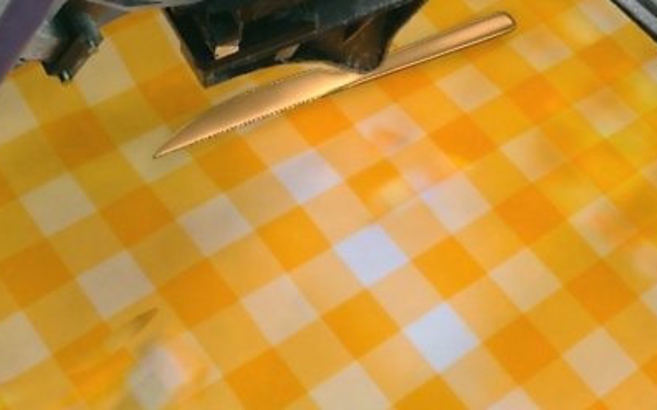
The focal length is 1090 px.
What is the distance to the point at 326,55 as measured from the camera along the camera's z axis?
18.25 inches

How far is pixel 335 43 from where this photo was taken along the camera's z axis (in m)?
0.462

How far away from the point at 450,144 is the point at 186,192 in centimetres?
13.5

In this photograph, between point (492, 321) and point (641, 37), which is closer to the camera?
point (492, 321)

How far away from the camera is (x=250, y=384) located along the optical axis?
0.469 metres

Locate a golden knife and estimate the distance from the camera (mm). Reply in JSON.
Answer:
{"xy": [255, 98], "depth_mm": 545}

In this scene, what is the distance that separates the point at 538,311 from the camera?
50.8 centimetres

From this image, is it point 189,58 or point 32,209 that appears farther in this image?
point 32,209

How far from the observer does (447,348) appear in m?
0.492

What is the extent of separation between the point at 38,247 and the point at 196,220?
0.071 meters

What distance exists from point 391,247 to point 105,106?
0.155m

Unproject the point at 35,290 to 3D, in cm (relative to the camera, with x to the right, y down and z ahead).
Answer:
(-12.8, 3.7, 47.8)

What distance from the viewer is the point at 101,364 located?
1.519ft

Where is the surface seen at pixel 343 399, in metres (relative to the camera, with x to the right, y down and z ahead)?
(0.006, 0.083, 0.472)

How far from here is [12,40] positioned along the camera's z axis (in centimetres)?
19.5

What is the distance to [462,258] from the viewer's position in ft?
1.697

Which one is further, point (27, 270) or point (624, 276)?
point (624, 276)

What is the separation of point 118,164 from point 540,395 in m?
0.221
